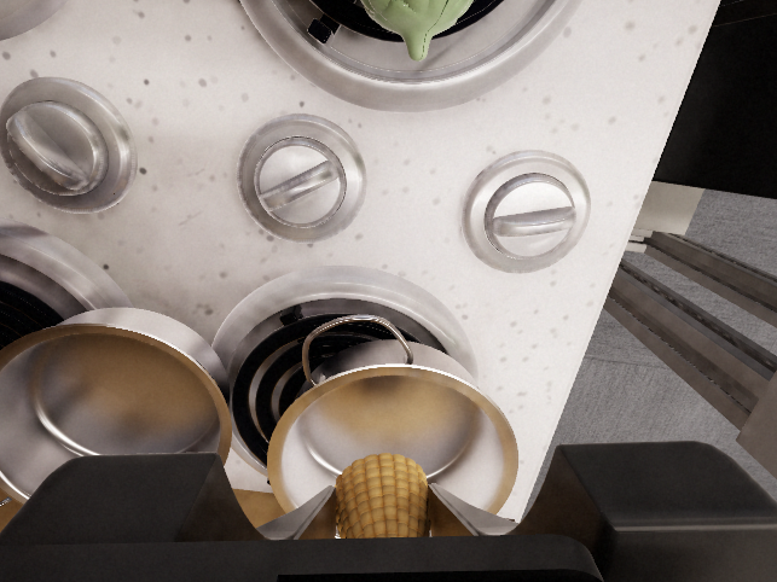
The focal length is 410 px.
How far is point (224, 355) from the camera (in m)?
0.183
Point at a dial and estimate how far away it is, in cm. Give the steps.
Position in the image: (541, 222)
Edge pixels: (497, 248), (561, 184)
Apparent size = sqrt((561 - 497)^2 + (248 - 184)^2) = 91 px
Actual size: about 3.4 cm
Depth = focal length * actual size / apparent size = 410 * 3.4 / 91 = 15.3 cm
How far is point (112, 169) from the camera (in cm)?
16.0
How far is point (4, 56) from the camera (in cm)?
15.1
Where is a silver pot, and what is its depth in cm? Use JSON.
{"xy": [65, 376], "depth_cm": 17.5}
